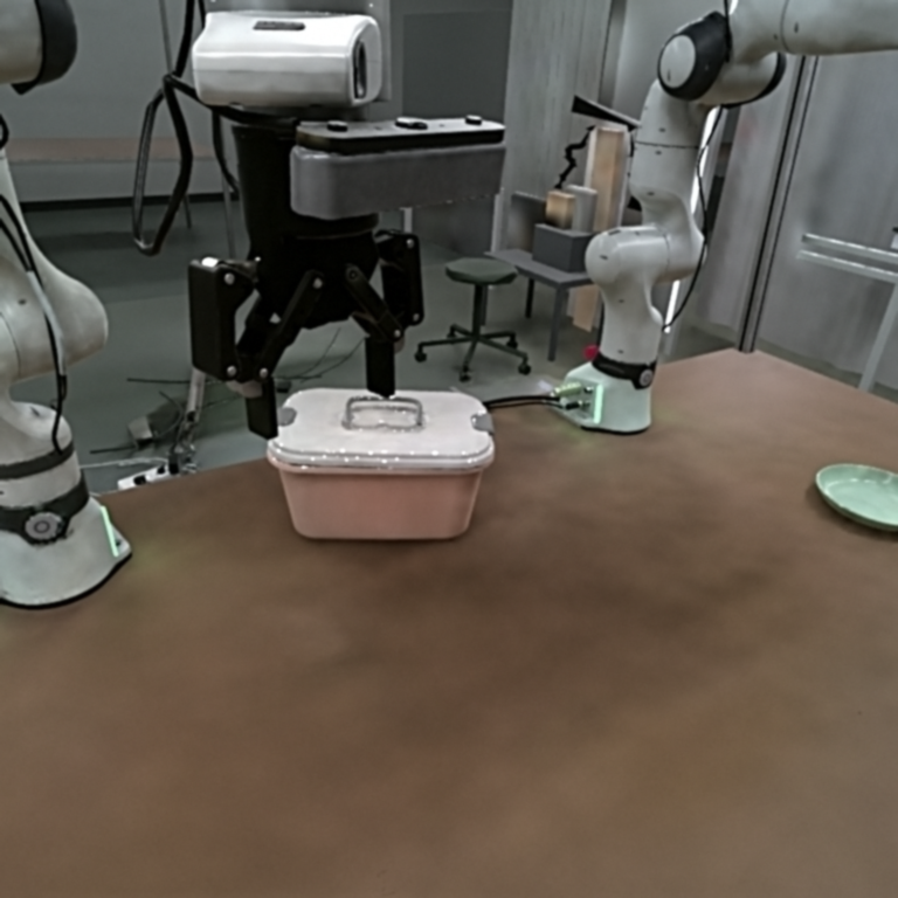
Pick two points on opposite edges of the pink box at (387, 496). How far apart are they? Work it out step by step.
Real size ≈ 27.8 cm
Edges: (285, 494), (474, 499)
Size in pixels = √((474 - 285)² + (499 - 494)²) = 189 px
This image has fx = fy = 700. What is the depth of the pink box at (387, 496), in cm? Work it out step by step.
Distance = focal length × real size / size in pixels = 700 × 27.8 / 189 = 103.0 cm
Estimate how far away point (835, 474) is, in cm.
127.9
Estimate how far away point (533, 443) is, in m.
1.362
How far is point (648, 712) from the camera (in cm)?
80.4
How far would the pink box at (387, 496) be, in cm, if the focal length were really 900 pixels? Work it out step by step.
Distance = focal length × real size / size in pixels = 900 × 27.8 / 189 = 132.4 cm
